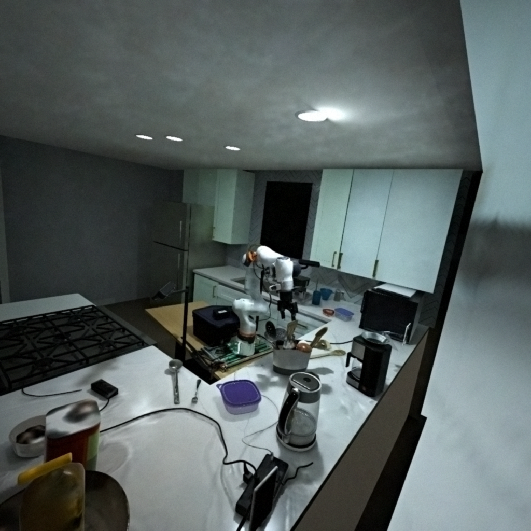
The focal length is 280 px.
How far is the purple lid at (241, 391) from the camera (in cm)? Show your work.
Physical size ≈ 16.8 cm
Opposite edges: (221, 395), (258, 389)
Size in the image = sqrt((258 - 221)^2 + (395 - 389)^2) = 37 px
Depth = focal length * physical size / size in the image = 280 * 16.8 / 37 = 127.1 cm
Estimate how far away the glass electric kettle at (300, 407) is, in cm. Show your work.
Physical size ≈ 14.1 cm
Opposite edges: (281, 405), (319, 410)
Size in the image = sqrt((319 - 281)^2 + (410 - 405)^2) = 38 px
Depth = focal length * physical size / size in the image = 280 * 14.1 / 38 = 103.9 cm
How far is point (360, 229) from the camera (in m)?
2.48
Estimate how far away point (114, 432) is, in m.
1.01
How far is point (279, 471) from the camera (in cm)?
89.8
